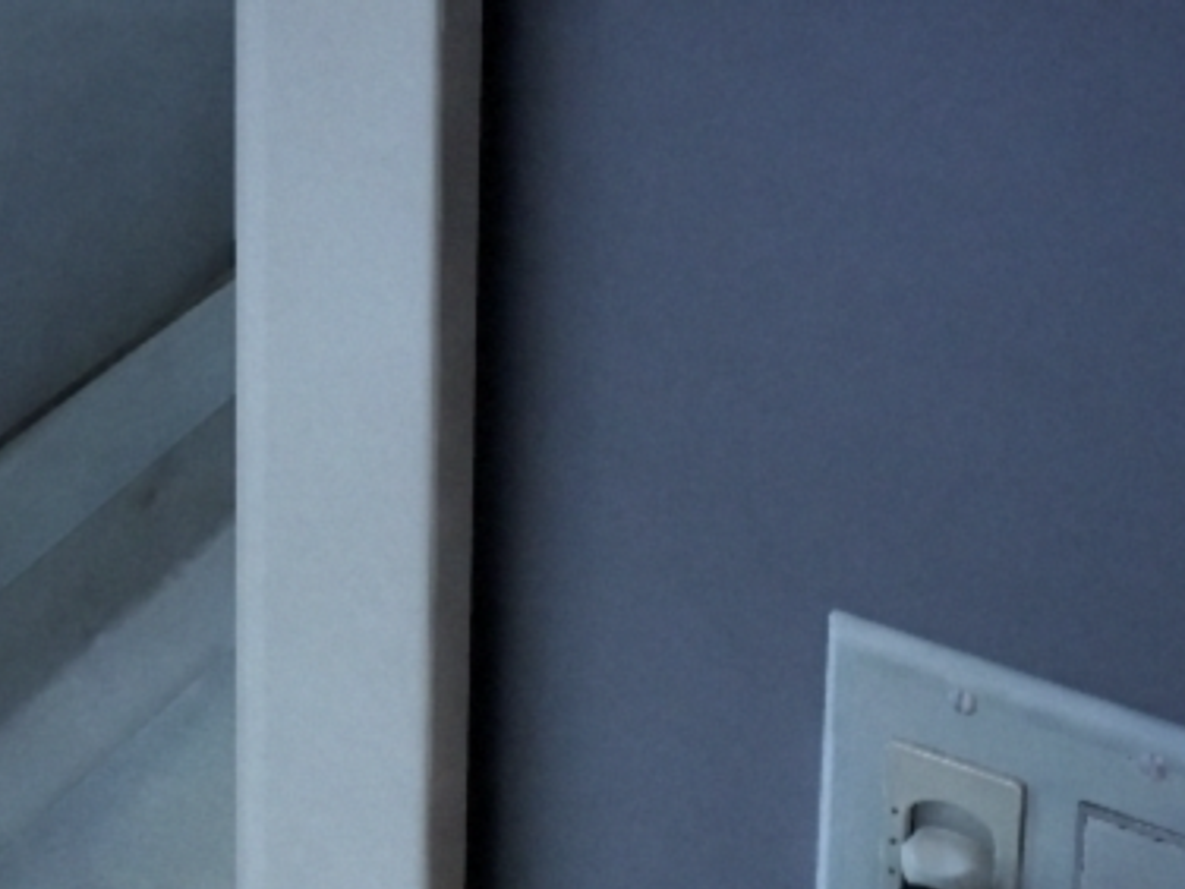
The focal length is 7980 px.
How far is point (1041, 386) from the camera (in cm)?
166.7
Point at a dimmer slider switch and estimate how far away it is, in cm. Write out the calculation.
Pixel: (924, 865)
Opposite edges: (901, 847), (992, 879)
Apparent span = √((992 − 901)² + (879 − 847)²) = 96 px
Actual span ≈ 2.1 cm
Depth = focal length × actual span ÷ apparent span = 7980 × 2.1 ÷ 96 = 174.6 cm
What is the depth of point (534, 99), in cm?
169.6
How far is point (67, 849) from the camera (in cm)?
368.2
